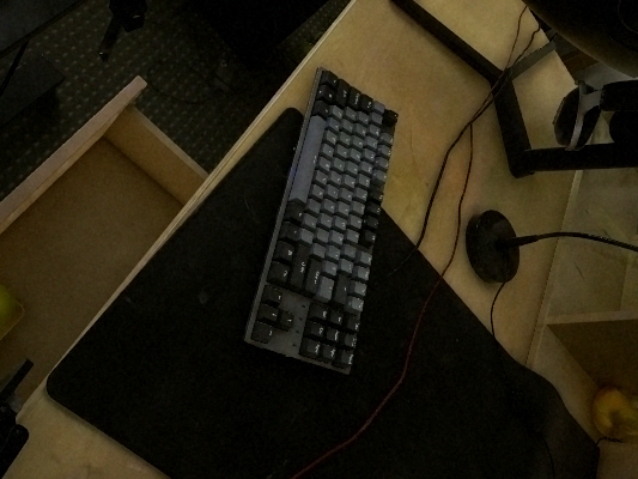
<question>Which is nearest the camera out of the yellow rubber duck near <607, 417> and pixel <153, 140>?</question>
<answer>Pixel <153, 140></answer>
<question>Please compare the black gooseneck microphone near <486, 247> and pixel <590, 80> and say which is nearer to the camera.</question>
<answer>The black gooseneck microphone near <486, 247></answer>
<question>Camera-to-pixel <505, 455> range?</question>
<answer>72.5 centimeters</answer>
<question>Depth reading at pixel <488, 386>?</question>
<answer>75.2 centimeters</answer>
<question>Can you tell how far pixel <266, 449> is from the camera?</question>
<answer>52.0 centimeters</answer>
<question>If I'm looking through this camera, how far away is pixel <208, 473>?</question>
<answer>48.2 centimeters</answer>
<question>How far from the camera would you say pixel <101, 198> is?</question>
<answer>62.9 centimeters</answer>
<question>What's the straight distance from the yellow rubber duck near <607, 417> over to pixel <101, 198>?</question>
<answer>87.5 centimeters</answer>
